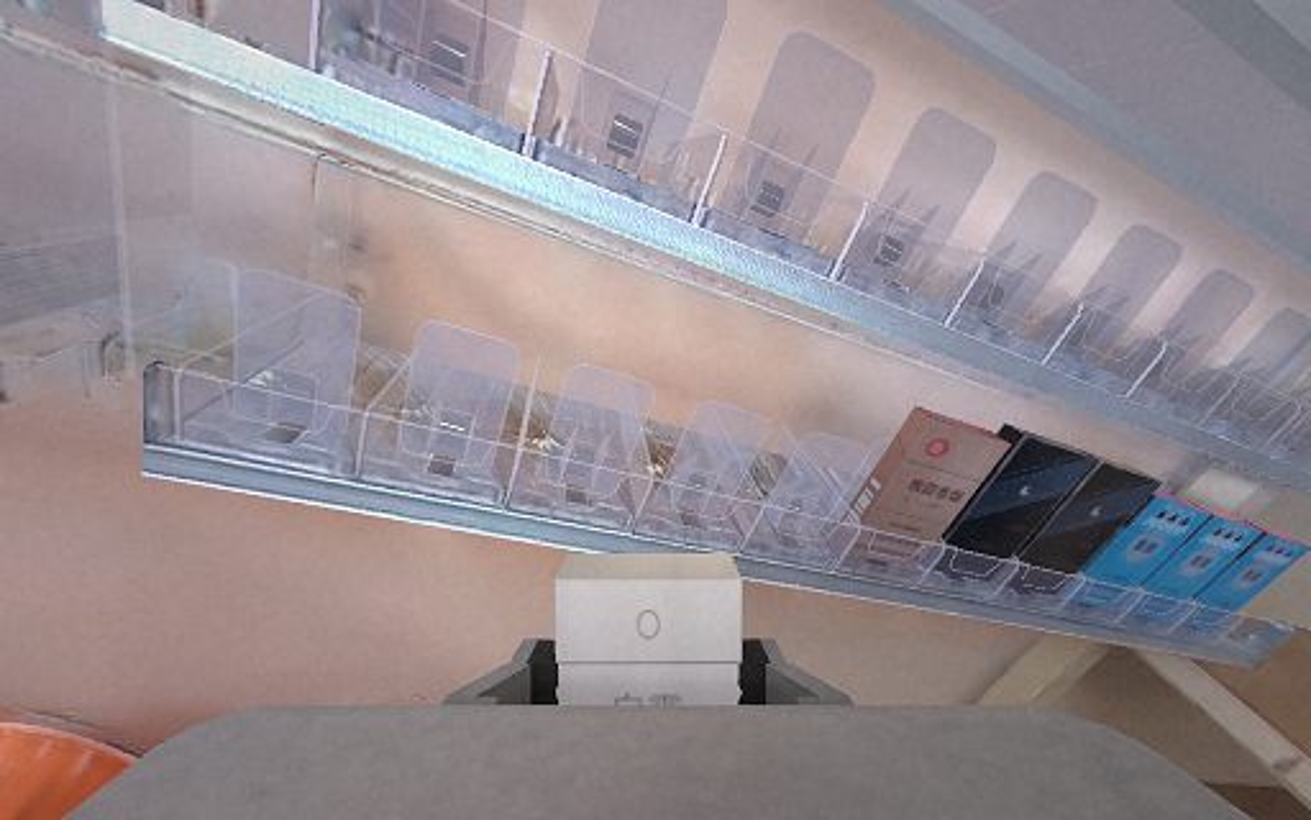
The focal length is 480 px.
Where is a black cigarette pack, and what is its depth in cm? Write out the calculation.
Location: (1092, 506)
Opposite edges: (1053, 571), (1125, 463)
Span in pixels = √((1125 − 1053)² + (571 − 463)²) = 130 px
Physical span ≈ 7.9 cm
Depth = focal length × physical span ÷ span in pixels = 480 × 7.9 ÷ 130 = 29.2 cm
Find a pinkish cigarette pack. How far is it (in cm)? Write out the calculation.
Location: (941, 485)
Opposite edges: (891, 532), (964, 423)
Span in pixels = √((964 − 891)² + (532 − 423)²) = 131 px
Physical span ≈ 7.1 cm
Depth = focal length × physical span ÷ span in pixels = 480 × 7.1 ÷ 131 = 26.0 cm
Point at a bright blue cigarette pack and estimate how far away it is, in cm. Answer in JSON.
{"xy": [1179, 582], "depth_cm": 33.2}
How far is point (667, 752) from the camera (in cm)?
9.3
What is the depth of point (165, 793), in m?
0.084
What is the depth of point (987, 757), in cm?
9.1
